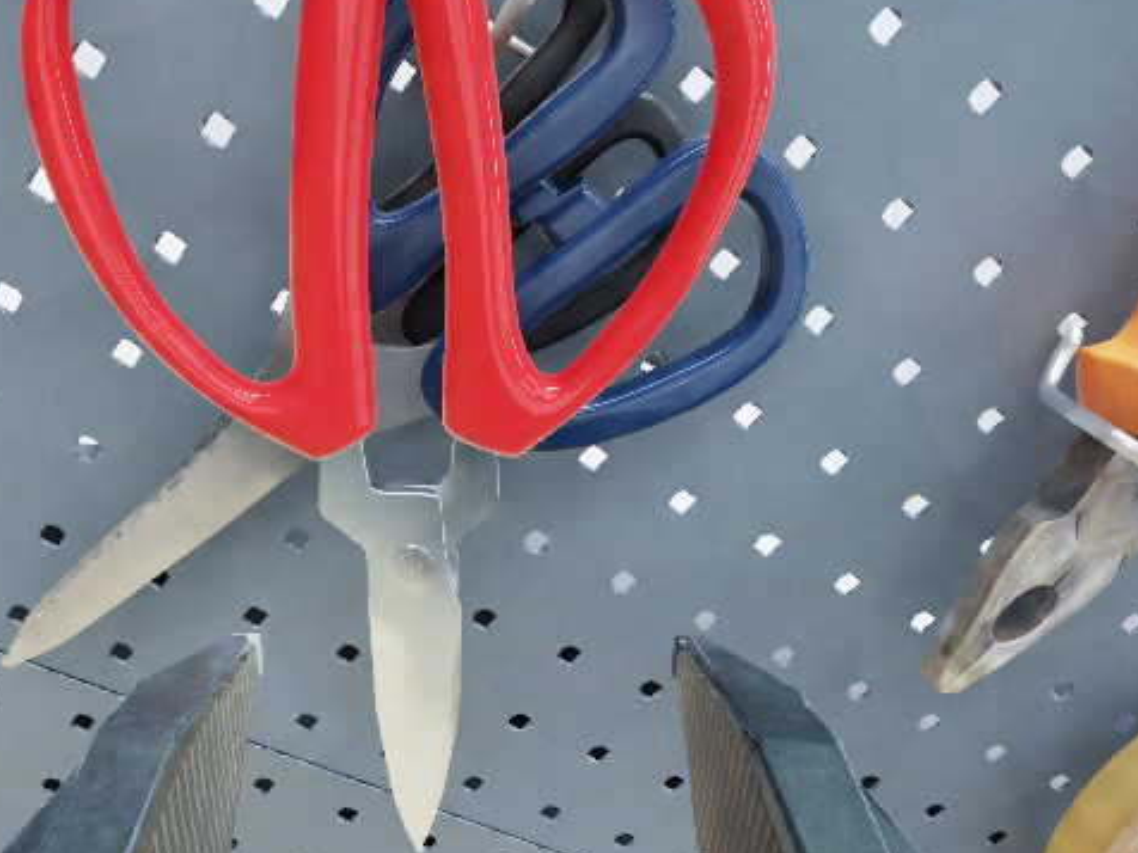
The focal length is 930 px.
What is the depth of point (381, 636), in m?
0.16
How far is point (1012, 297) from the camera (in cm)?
19.6
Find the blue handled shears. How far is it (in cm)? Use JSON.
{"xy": [555, 130], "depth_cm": 14.5}
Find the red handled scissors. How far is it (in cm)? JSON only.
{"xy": [386, 524], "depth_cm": 14.7}
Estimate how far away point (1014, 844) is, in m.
0.28
